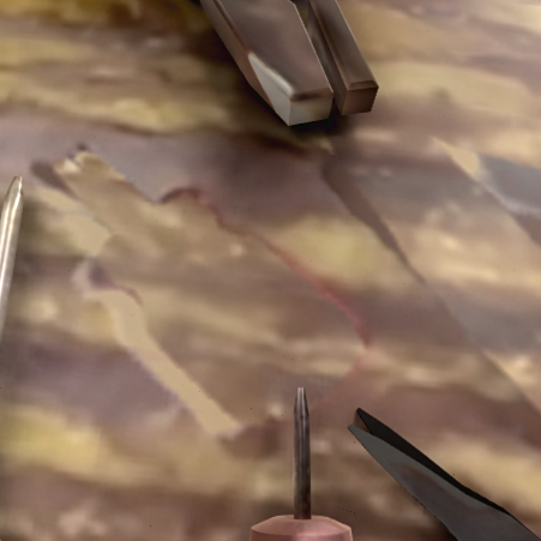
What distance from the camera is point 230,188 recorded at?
12.0 cm

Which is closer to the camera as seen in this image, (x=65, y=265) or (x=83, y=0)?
(x=65, y=265)

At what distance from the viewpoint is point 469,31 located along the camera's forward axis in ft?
0.440

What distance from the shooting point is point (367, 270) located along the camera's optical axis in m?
0.115

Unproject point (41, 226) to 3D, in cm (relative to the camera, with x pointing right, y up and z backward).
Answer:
(-4.9, 0.9, -11.7)

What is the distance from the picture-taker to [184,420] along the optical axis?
105 millimetres

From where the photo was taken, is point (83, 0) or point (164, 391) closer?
point (164, 391)

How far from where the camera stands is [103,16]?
0.133m

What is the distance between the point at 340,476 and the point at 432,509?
1.7 cm

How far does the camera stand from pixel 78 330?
0.110m

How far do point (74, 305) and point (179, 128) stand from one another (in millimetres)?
45

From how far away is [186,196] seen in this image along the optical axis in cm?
11.9

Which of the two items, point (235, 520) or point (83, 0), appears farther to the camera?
point (83, 0)

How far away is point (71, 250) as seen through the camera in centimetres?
11.5

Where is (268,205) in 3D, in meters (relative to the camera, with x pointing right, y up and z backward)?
(-0.001, 0.014, -0.119)

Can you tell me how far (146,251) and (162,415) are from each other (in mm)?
34

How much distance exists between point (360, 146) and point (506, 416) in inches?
2.56

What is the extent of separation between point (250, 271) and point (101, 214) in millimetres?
34

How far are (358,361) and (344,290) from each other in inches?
0.59

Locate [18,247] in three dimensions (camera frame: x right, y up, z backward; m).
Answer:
(-0.053, 0.005, -0.115)

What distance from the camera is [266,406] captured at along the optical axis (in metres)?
0.106
